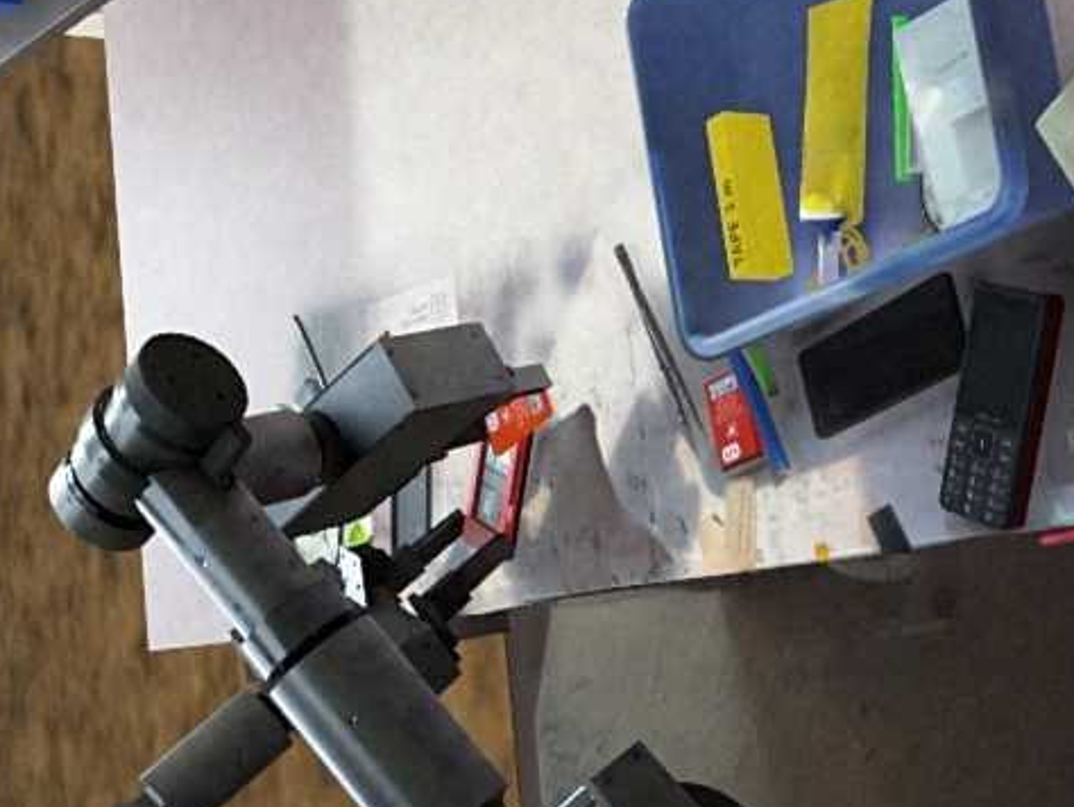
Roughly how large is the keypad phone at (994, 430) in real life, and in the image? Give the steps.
Actual size ≈ 11.4 cm
Edge pixels: (978, 522), (1021, 285)
Size in pixels = sqrt((1021 - 978)^2 + (522 - 285)^2) = 241 px
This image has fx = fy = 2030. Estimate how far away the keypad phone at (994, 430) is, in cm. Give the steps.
Depth = focal length * actual size / size in pixels = 2030 * 11.4 / 241 = 96.0 cm
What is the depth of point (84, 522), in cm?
96.6
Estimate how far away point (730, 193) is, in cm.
107.8
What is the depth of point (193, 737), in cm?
127.4
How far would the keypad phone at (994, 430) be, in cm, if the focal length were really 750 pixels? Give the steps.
Depth = focal length * actual size / size in pixels = 750 * 11.4 / 241 = 35.5 cm
